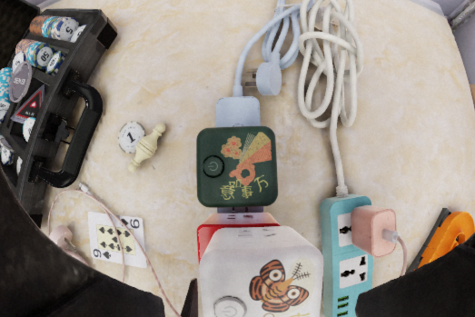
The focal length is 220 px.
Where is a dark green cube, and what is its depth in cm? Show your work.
Location: (242, 171)
Edges: (235, 126), (237, 207)
Size in pixels = sqrt((237 - 235)^2 + (207 - 126)^2) = 81 px
Physical size ≈ 5.6 cm
Depth = focal length * physical size / size in pixels = 220 * 5.6 / 81 = 15.2 cm
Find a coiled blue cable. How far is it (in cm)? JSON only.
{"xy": [268, 78], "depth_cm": 21.5}
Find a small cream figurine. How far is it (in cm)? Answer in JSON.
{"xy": [148, 150], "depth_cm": 22.0}
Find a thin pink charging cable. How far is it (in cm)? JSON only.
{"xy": [86, 189], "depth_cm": 22.5}
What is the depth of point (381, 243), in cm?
15.3
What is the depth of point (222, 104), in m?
0.219
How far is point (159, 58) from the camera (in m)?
0.259
